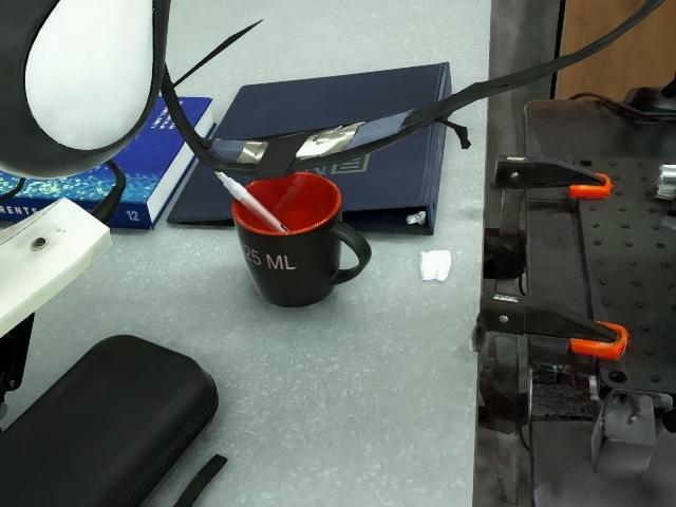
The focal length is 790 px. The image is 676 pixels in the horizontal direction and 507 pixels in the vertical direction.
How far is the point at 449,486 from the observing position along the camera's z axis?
0.52 m

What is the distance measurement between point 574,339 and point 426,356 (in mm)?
111

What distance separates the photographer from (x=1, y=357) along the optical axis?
1.772 feet

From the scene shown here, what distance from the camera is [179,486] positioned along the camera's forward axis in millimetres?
533

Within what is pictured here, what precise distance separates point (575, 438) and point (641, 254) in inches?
7.84

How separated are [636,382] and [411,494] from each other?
0.18m

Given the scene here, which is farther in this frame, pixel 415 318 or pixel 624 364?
pixel 415 318

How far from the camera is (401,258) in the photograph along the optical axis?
2.321ft

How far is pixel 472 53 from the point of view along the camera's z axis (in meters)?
1.03

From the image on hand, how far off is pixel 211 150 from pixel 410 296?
241mm

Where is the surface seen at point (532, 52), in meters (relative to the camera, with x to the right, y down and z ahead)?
(0.378, -0.390, 1.526)

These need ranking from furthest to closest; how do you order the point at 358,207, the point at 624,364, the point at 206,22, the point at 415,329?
the point at 206,22 → the point at 358,207 → the point at 415,329 → the point at 624,364

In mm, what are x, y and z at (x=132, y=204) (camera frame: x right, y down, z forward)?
(-196, -47, 753)

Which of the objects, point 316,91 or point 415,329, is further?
point 316,91

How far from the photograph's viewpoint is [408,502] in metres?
0.51

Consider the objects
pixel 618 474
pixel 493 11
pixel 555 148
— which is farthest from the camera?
pixel 493 11

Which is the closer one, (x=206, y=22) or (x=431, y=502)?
(x=431, y=502)

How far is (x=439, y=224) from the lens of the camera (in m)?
0.74

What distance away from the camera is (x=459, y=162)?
2.710ft

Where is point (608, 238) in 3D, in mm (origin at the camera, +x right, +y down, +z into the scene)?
(232, -13, 674)

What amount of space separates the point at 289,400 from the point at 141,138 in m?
0.39

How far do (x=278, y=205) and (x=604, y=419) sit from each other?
32.7 cm

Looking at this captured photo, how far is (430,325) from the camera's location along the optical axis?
63.7cm
